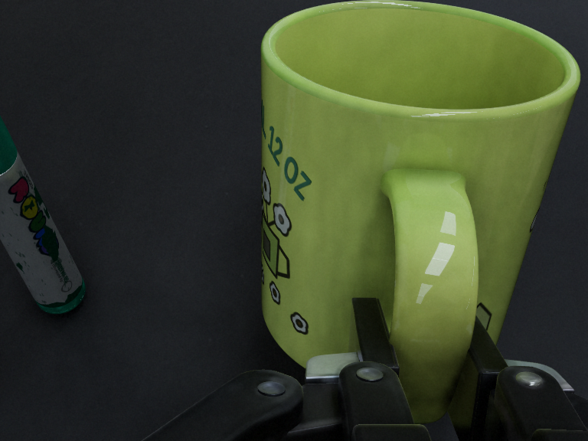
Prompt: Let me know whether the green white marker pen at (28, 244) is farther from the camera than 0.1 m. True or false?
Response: true

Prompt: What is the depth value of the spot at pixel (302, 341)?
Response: The camera depth at the spot at pixel (302, 341) is 0.21 m.

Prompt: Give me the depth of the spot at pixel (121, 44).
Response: The picture puts the spot at pixel (121, 44) at a depth of 0.36 m.

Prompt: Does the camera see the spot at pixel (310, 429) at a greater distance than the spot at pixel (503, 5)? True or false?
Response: false

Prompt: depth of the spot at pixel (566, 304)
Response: Looking through the camera, the spot at pixel (566, 304) is about 0.27 m away.

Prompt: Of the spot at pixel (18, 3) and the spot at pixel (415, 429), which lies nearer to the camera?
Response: Looking at the spot at pixel (18, 3) and the spot at pixel (415, 429), the camera sits closer to the spot at pixel (415, 429).

